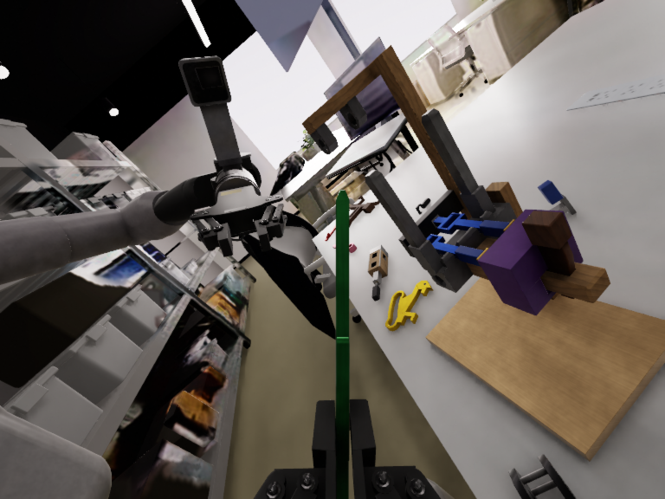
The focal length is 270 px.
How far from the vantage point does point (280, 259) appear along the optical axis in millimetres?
1125

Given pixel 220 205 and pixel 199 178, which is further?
pixel 199 178

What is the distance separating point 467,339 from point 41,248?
611 millimetres

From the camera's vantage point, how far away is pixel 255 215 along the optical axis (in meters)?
0.264

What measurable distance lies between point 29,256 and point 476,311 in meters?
0.624

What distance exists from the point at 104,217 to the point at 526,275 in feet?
2.173

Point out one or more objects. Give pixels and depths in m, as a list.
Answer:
- long green bar (341, 277): 0.102 m
- dark brown wooden bar (554, 225): 0.144 m

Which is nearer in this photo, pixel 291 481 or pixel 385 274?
pixel 291 481

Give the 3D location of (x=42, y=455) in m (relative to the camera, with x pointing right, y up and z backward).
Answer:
(-0.271, -0.192, -0.256)

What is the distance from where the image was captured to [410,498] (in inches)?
3.16

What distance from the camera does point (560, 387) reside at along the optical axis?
22.4 centimetres

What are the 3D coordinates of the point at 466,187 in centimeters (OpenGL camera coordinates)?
(10.9, 5.0, -22.2)

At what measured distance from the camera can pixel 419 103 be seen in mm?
236

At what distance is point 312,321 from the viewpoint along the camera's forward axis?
1.140 metres

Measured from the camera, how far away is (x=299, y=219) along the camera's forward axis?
151.2 cm

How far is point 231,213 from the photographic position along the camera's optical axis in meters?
0.255

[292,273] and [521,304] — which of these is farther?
[292,273]

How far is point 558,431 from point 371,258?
37.2 centimetres
